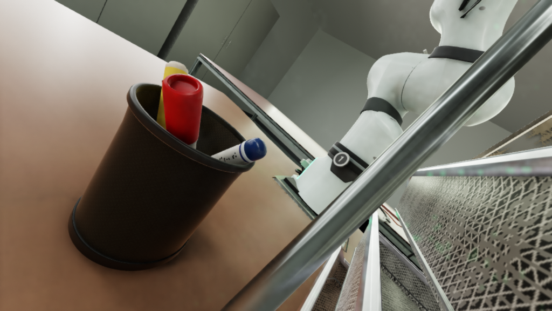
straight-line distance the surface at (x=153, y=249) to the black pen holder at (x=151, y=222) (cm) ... 2.6
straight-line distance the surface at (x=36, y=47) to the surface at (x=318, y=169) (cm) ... 48.1
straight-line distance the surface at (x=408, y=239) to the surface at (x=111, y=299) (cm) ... 18.3
